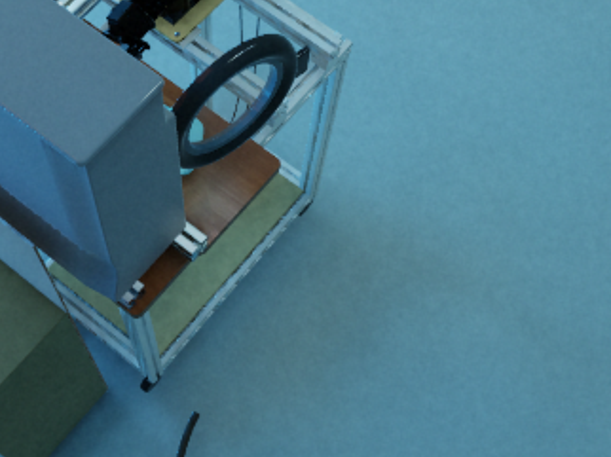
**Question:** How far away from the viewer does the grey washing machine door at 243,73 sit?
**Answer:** around 1.25 m

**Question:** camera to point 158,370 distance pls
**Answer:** around 1.97 m

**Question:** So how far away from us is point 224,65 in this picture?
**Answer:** around 1.18 m

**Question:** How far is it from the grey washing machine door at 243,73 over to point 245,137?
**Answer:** around 0.16 m

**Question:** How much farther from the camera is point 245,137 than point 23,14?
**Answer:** around 0.38 m

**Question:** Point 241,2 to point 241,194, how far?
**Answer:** around 0.38 m

